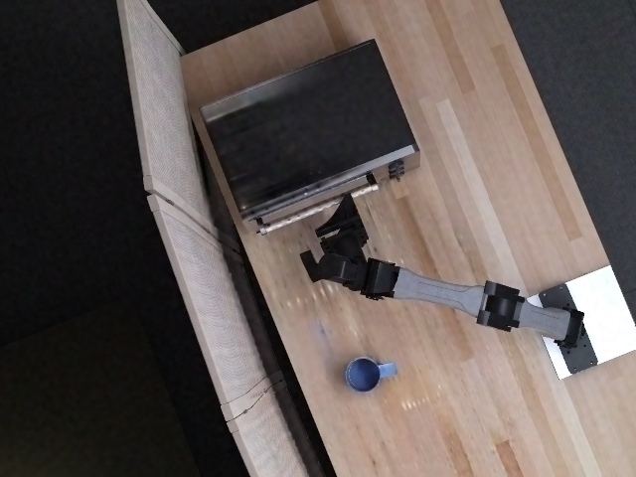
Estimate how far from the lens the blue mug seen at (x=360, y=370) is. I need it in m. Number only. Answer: 3.67
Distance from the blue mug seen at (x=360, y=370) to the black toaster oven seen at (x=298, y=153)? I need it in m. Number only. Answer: 0.54
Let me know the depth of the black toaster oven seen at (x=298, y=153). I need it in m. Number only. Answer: 3.48
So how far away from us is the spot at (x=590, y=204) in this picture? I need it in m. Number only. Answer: 4.46
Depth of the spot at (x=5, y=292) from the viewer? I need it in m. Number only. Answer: 4.49
